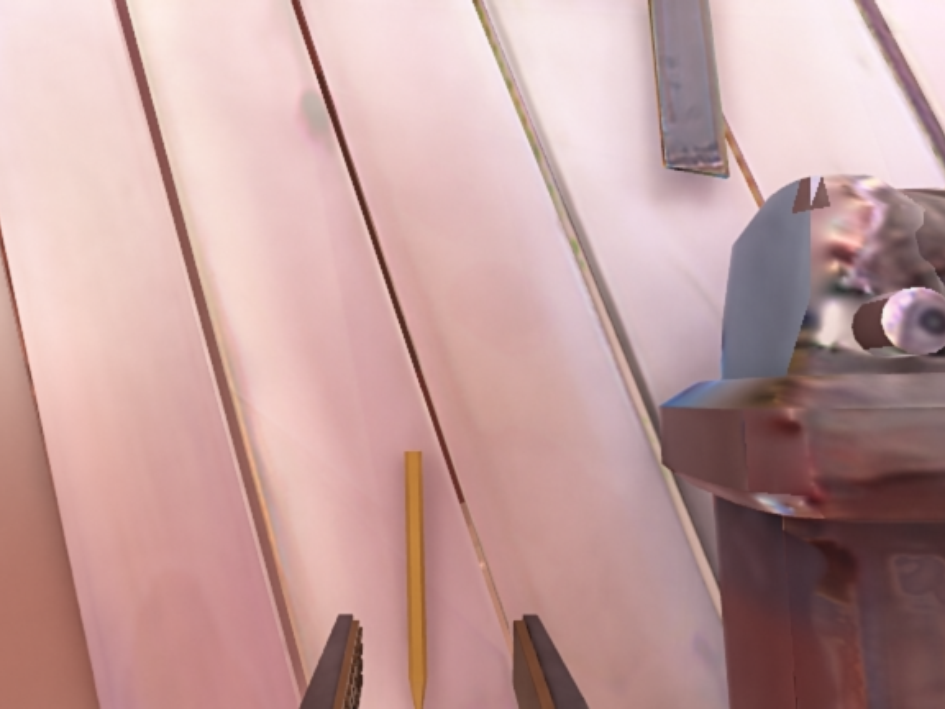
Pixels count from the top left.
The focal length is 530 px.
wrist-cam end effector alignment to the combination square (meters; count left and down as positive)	[-0.103, -0.202]
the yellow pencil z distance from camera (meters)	0.176
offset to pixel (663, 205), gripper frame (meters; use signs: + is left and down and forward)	[-0.092, -0.143, 0.061]
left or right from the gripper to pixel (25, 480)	left
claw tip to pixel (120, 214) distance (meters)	0.202
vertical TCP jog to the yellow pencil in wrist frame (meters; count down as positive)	0.023
